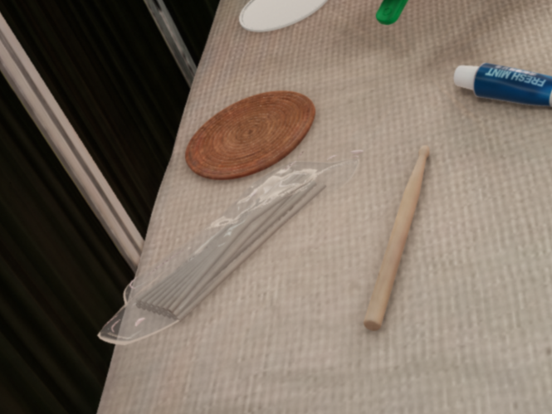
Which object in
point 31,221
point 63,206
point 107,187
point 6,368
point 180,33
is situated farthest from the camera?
point 180,33

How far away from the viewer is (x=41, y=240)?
105.1cm

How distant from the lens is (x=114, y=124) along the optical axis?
1.302 meters

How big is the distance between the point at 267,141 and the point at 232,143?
49 millimetres

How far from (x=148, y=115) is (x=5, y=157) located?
17.26 inches

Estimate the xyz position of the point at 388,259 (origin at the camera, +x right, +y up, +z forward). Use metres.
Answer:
(0.100, -0.047, 0.810)

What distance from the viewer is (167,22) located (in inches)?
62.27

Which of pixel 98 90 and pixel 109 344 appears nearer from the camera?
pixel 109 344

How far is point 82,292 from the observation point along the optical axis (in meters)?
1.109

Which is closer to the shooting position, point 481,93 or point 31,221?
point 481,93

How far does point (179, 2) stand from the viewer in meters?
1.606

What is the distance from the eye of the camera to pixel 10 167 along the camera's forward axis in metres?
1.023

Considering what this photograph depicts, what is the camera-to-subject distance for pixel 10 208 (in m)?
1.008

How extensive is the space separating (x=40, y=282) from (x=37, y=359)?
8.8 cm

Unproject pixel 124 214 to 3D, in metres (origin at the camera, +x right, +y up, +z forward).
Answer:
(-0.207, -0.010, 1.241)

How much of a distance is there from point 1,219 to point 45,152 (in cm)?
13.9

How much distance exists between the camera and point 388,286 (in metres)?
0.789
